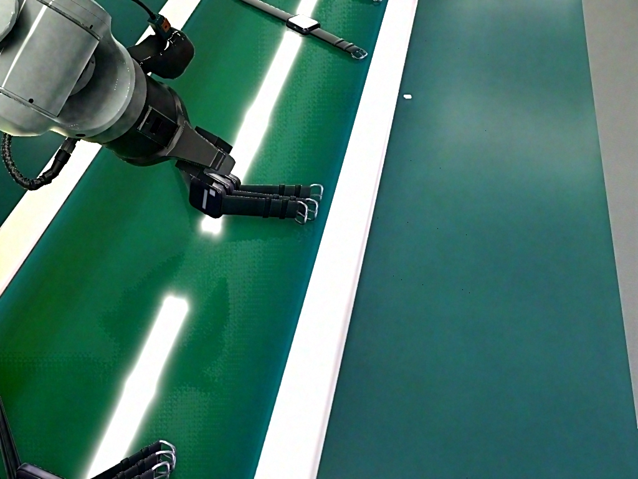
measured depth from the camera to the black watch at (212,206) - 867 mm
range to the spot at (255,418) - 693 mm
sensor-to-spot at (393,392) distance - 726 mm
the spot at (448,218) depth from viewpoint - 916 mm
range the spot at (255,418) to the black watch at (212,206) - 253 mm
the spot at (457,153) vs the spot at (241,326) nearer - the spot at (241,326)
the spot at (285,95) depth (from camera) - 1075 mm
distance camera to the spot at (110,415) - 681 mm
